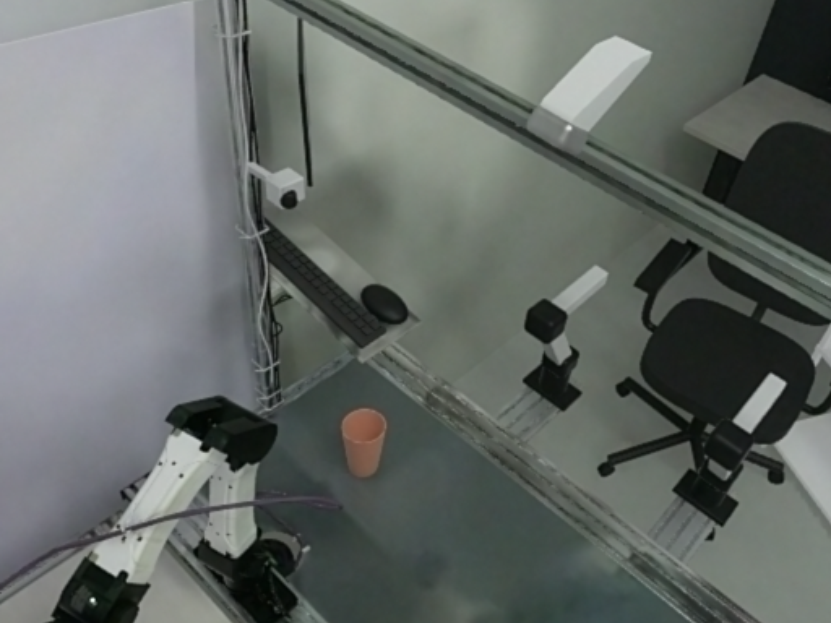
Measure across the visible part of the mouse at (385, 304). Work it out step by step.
Physical size ≈ 9.9 cm
Edge pixels: (366, 285), (403, 322)
Apparent size = √((403 - 366)² + (322 - 285)²) = 52 px
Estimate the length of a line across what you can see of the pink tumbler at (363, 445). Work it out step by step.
Physical size ≈ 13.4 cm
Edge pixels: (363, 408), (363, 476)
Apparent size = 476 - 408 = 68 px
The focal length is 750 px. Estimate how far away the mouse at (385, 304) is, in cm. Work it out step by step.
Depth = focal length × physical size / apparent size = 750 × 9.9 / 52 = 142.8 cm
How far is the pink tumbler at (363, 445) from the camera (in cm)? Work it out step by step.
Depth = focal length × physical size / apparent size = 750 × 13.4 / 68 = 147.8 cm
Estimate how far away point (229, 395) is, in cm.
148.0
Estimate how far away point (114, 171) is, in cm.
102.7
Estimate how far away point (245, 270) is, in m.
1.295
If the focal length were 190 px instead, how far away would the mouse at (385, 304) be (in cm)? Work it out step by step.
Depth = focal length × physical size / apparent size = 190 × 9.9 / 52 = 36.2 cm
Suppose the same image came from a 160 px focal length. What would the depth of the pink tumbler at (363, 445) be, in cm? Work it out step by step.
Depth = focal length × physical size / apparent size = 160 × 13.4 / 68 = 31.5 cm
